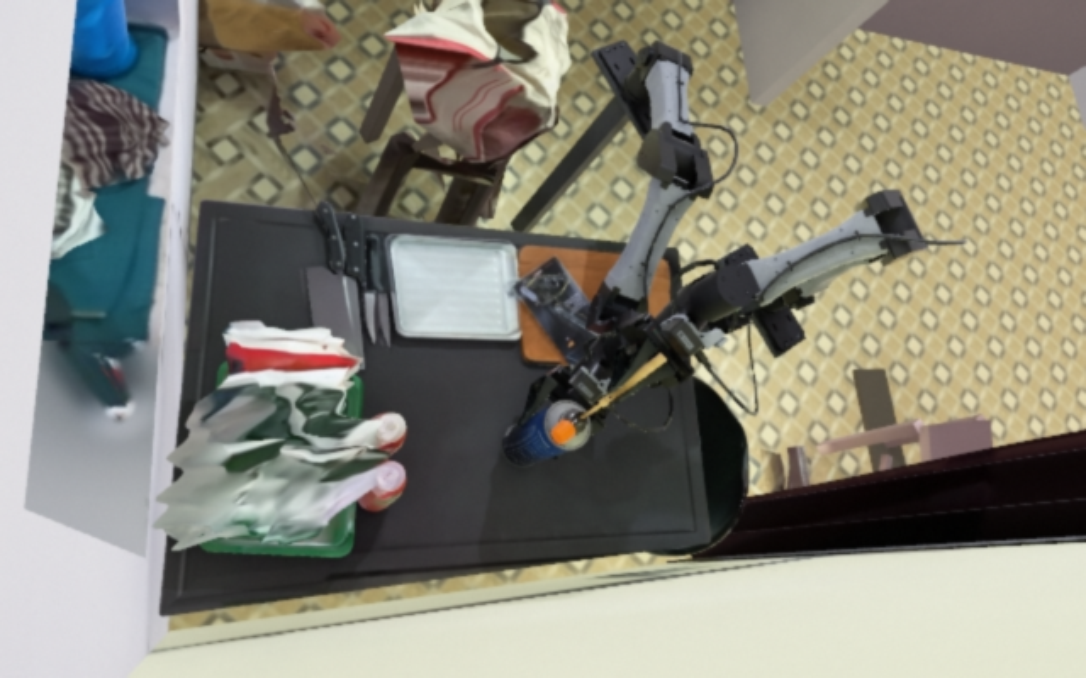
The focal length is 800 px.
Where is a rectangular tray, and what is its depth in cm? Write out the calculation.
Pixel: (426, 297)
Edges: (390, 287), (510, 287)
Apparent span = 510 − 390 = 120 px
True span ≈ 19.9 cm
Depth = focal length × true span / apparent span = 800 × 19.9 / 120 = 132.7 cm
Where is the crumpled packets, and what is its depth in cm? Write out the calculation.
Pixel: (265, 434)
Edges: (242, 537), (332, 335)
Apparent span = √((332 − 242)² + (537 − 335)²) = 221 px
True span ≈ 27.3 cm
Depth = focal length × true span / apparent span = 800 × 27.3 / 221 = 98.8 cm
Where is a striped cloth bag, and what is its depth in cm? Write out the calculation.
Pixel: (508, 87)
Edges: (403, 81), (559, 81)
Apparent span = 559 − 403 = 156 px
True span ≈ 30.8 cm
Depth = focal length × true span / apparent span = 800 × 30.8 / 156 = 157.9 cm
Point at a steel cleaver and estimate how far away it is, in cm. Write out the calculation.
Pixel: (347, 326)
Edges: (309, 288), (356, 283)
Apparent span = √((356 − 309)² + (288 − 283)²) = 47 px
True span ≈ 6.9 cm
Depth = focal length × true span / apparent span = 800 × 6.9 / 47 = 117.4 cm
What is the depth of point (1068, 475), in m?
1.090
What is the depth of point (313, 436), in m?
1.030
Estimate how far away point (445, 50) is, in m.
1.457
